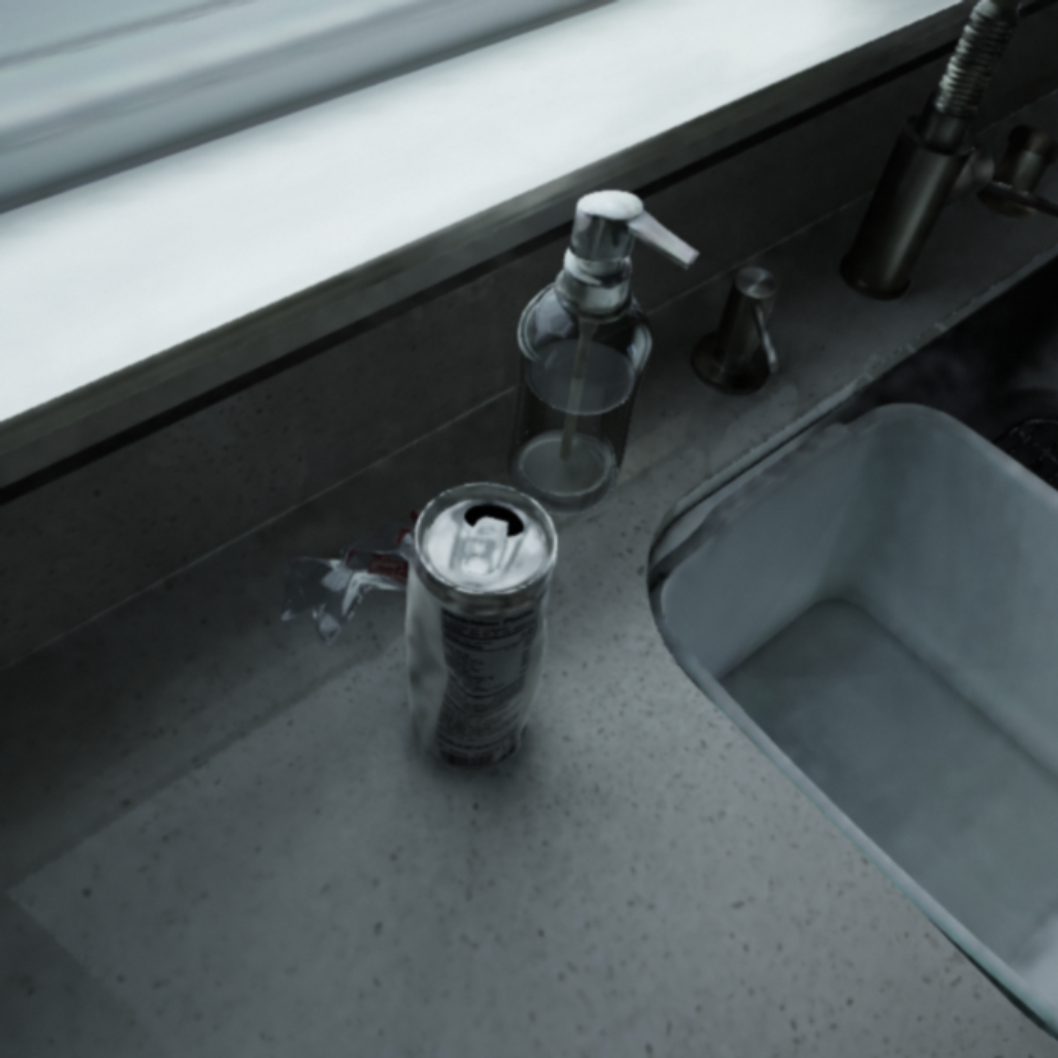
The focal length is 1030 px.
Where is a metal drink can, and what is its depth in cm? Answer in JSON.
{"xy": [468, 629], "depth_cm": 39.4}
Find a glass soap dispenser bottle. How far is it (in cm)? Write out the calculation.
Pixel: (595, 369)
Opposite edges: (514, 390), (632, 413)
Size in the image = √((632 - 514)² + (413 - 390)²) = 120 px
Real size ≈ 6.3 cm
Distance = focal length · real size / size in the image = 1030 · 6.3 / 120 = 54.1 cm
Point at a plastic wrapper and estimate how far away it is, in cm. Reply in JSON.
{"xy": [305, 586], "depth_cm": 54.1}
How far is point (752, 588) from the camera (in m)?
0.752
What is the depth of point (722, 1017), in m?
0.459
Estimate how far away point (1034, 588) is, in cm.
75.0
